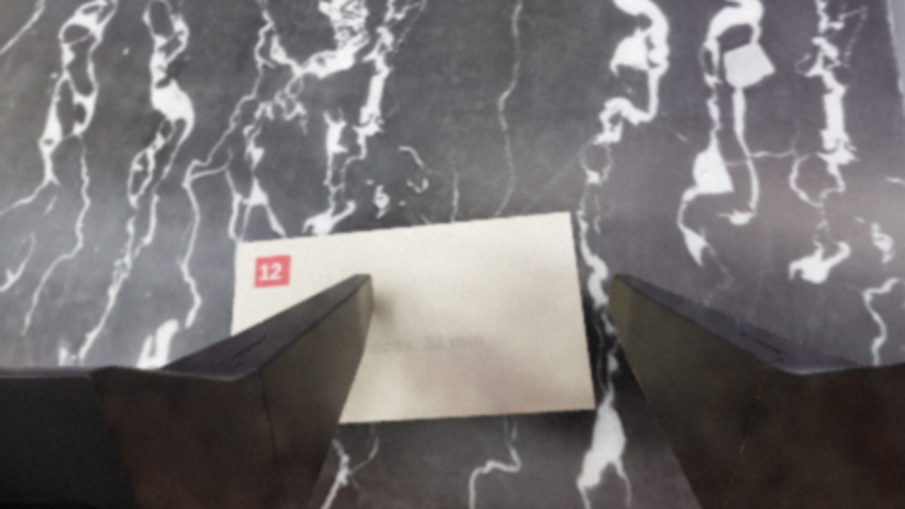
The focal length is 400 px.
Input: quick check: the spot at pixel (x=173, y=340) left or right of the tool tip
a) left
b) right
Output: a)
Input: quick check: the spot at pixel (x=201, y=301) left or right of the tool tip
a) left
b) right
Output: a)
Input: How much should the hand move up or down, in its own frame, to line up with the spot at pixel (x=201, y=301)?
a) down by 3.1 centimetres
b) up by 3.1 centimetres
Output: a)
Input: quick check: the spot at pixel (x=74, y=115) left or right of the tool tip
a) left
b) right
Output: a)
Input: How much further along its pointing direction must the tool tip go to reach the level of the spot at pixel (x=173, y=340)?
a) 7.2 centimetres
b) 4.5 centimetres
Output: b)
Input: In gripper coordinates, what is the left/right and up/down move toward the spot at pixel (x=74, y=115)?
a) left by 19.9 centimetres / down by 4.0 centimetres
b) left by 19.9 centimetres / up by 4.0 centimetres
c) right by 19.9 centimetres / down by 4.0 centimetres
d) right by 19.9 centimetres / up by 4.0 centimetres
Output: b)
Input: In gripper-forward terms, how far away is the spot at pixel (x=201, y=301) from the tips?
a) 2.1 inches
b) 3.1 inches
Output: a)
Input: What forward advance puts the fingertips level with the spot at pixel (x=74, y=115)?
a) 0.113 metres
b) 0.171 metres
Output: a)
